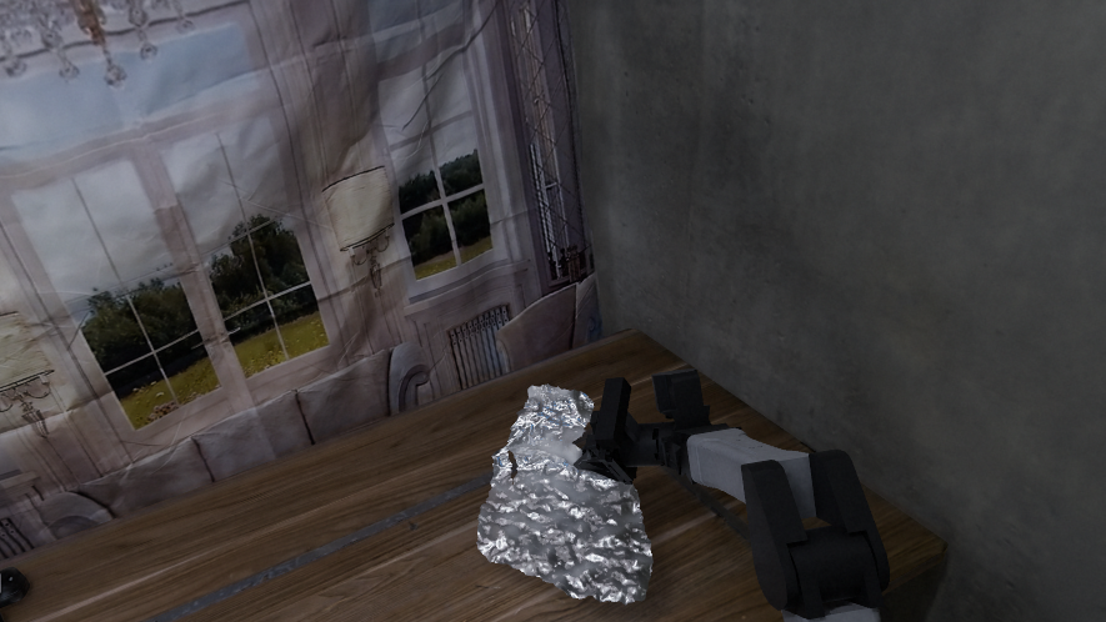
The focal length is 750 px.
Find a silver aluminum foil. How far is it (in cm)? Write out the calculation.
Location: (545, 513)
Edges: (493, 475), (639, 507)
Apparent size = √((639 − 493)² + (507 − 475)²) = 149 px
Physical size ≈ 22.4 cm
Distance = focal length × physical size ÷ apparent size = 750 × 22.4 ÷ 149 = 112.8 cm
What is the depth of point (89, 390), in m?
1.125
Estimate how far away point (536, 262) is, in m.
1.472
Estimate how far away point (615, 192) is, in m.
1.537
